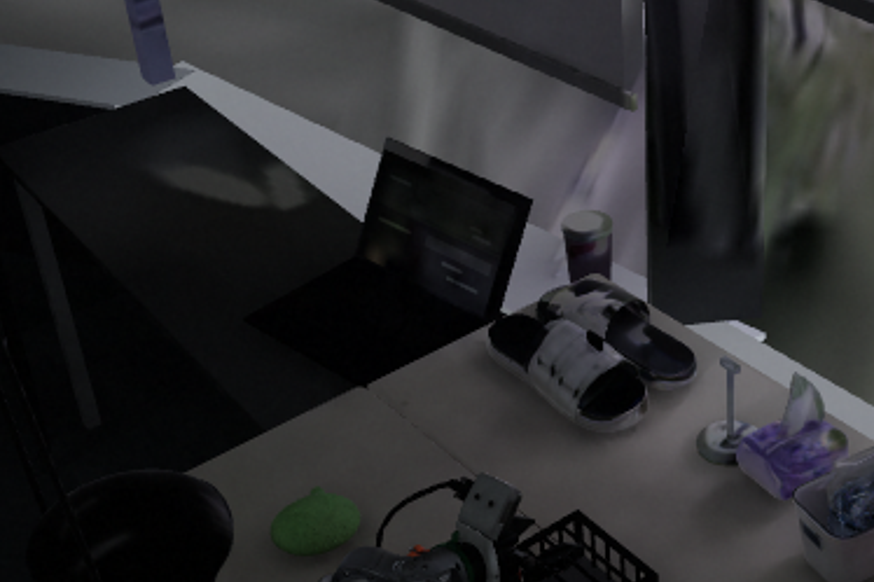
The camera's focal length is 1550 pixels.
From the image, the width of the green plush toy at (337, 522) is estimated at 0.10 m.
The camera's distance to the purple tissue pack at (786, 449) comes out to 1.82 m.
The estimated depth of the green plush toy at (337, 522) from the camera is 1.78 m.
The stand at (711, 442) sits 1.93 m from the camera.
